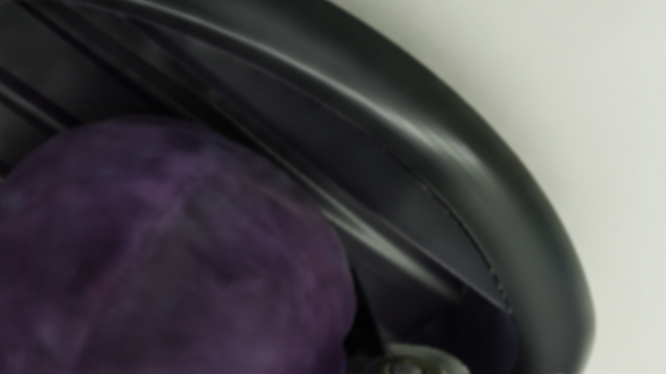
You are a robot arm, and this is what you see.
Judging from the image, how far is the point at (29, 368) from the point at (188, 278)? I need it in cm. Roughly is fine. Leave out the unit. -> 3
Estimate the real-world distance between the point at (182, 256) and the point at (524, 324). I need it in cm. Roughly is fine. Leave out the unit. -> 8
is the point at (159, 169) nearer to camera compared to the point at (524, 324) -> yes
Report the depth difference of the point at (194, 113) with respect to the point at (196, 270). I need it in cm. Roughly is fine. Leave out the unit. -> 4
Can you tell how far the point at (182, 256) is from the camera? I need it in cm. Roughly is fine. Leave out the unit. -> 14
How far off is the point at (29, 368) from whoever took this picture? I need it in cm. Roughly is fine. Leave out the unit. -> 14
